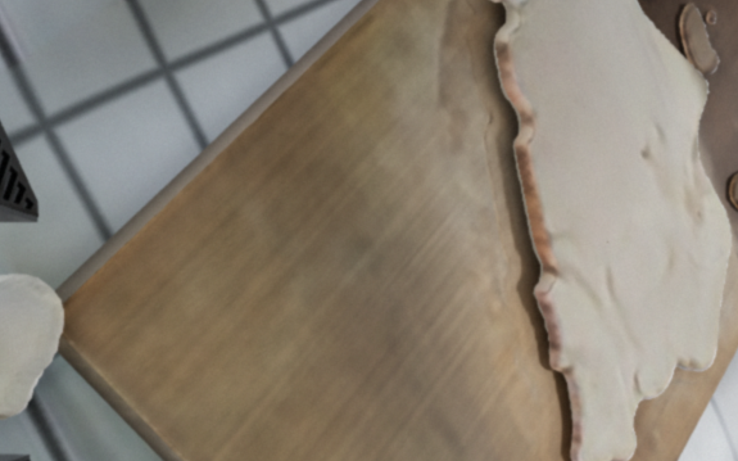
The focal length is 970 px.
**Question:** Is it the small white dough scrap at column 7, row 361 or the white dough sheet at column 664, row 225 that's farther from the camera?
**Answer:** The white dough sheet

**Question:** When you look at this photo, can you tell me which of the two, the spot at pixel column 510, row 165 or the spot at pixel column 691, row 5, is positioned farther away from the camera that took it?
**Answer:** The spot at pixel column 691, row 5

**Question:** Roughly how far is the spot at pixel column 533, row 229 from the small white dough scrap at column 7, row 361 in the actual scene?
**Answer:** ~17 cm

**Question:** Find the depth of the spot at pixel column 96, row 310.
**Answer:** ~23 cm

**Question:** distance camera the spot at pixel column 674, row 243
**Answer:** ~35 cm

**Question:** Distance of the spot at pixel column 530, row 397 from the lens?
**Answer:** ~31 cm

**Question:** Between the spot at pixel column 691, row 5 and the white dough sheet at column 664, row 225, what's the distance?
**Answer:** ~9 cm

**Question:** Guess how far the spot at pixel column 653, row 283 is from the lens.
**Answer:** ~34 cm

